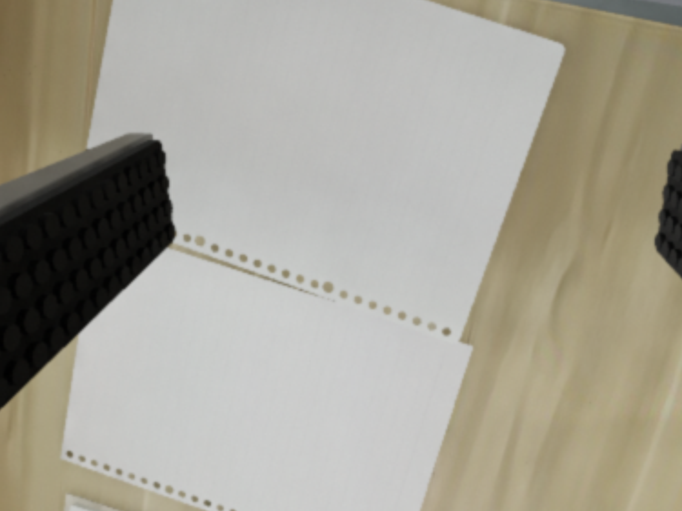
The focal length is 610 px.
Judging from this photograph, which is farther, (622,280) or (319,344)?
(319,344)

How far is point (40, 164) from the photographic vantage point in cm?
41.5

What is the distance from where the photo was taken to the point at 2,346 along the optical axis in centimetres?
7.6

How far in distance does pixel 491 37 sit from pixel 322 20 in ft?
0.309

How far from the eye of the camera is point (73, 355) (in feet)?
1.460

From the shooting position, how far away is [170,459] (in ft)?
1.452

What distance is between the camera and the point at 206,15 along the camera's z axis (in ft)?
1.179

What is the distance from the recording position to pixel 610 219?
327mm

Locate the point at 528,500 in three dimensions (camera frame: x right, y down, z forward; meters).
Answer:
(0.120, 0.155, 0.382)

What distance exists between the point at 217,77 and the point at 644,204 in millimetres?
254

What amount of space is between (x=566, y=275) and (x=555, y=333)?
0.036m

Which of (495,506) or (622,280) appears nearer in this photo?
(622,280)

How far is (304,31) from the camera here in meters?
0.346

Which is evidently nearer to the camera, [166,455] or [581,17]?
[581,17]

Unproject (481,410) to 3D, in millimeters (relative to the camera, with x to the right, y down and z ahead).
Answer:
(88, 96, 375)

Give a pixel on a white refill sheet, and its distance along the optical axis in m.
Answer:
(211, 62), 0.365 m

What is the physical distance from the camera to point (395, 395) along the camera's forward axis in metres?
0.386

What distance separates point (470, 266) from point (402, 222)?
4.7cm
